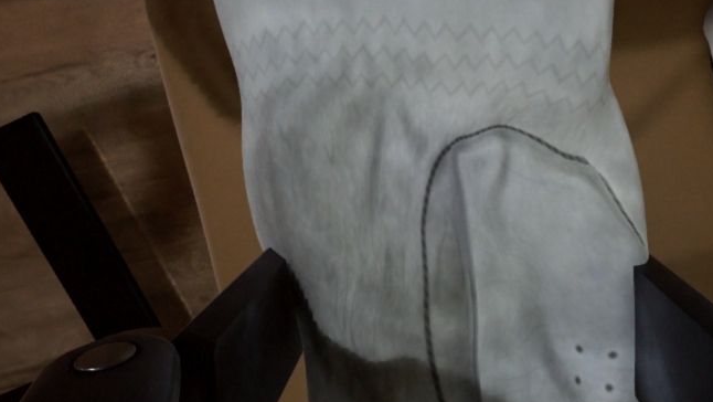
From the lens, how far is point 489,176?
0.245 feet

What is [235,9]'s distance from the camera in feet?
0.270

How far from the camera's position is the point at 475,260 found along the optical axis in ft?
0.244

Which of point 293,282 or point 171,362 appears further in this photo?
point 293,282

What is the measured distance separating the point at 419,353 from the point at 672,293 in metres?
0.038

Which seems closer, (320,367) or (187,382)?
(187,382)

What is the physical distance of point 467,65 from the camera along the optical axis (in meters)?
0.075

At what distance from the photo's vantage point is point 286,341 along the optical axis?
0.276ft

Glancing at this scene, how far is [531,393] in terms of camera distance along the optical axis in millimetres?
73

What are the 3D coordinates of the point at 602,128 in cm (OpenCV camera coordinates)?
(4.3, -1.2, 7.5)

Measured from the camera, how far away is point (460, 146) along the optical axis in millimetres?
78

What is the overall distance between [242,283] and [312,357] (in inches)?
0.70

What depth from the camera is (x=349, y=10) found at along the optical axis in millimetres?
77

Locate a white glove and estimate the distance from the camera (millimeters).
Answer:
(459,334), 73 millimeters

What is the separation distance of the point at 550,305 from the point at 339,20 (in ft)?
0.194

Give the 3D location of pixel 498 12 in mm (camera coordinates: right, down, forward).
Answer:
(24, -31, 73)
